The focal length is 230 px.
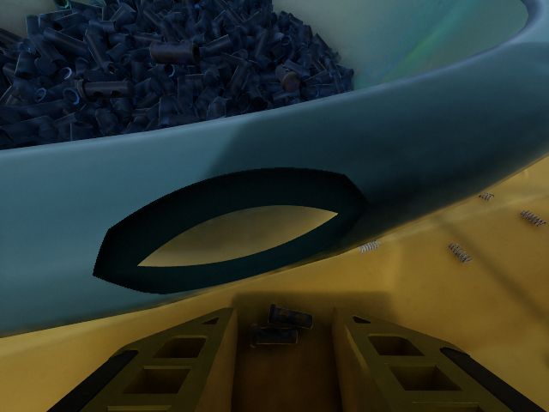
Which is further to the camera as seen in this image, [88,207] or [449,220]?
[449,220]

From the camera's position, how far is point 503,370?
0.081m

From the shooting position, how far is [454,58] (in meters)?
0.090

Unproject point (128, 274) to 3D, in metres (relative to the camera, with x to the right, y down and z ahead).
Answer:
(-0.010, 0.005, 0.015)

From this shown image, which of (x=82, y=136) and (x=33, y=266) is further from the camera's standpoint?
(x=82, y=136)

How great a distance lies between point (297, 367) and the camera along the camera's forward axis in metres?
0.082

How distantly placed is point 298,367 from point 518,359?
79 mm

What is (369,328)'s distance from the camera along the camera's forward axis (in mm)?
68

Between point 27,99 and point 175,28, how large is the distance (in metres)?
0.093

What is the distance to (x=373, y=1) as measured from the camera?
0.153 m

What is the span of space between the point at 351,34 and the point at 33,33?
0.193m

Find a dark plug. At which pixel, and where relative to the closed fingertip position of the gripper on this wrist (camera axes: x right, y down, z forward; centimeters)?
[291,316], offset (0.2, 0.0, 0.0)

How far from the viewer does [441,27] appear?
0.109m

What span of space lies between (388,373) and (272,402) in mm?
47

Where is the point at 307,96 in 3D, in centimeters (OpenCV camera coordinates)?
(2.3, -7.5, 16.0)

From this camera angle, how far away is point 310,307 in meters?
0.095

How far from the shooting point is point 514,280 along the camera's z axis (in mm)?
101
